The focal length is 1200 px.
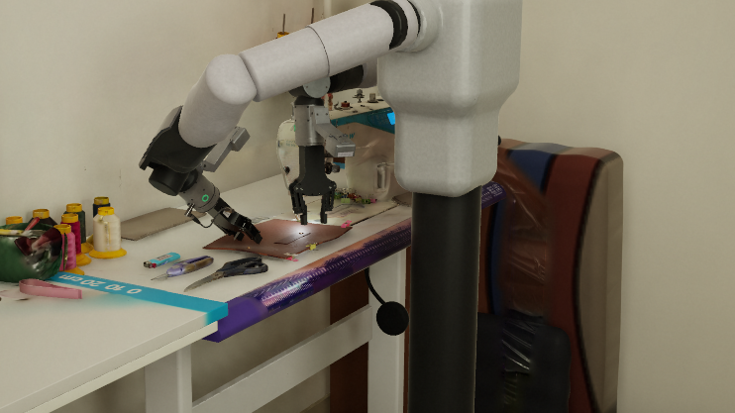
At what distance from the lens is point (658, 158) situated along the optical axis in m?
3.090

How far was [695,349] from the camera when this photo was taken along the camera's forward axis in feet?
10.311

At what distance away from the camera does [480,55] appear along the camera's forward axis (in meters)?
2.058

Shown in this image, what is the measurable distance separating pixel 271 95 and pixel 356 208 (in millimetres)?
798

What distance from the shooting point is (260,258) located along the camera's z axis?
222.3 centimetres

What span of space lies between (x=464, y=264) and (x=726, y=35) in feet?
3.740

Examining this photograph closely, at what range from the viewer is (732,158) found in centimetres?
299.9

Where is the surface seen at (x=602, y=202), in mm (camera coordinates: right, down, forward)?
(571, -10, 2915)

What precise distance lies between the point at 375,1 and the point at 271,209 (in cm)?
81.3

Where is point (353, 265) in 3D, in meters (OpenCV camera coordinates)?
(-0.028, 0.114, 2.305)

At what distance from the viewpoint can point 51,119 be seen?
2292 mm

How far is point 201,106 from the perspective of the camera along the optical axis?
1888mm

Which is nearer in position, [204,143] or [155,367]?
[204,143]

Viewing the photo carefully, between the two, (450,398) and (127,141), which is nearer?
(450,398)

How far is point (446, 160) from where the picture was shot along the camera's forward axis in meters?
2.132

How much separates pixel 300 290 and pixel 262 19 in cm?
96.3
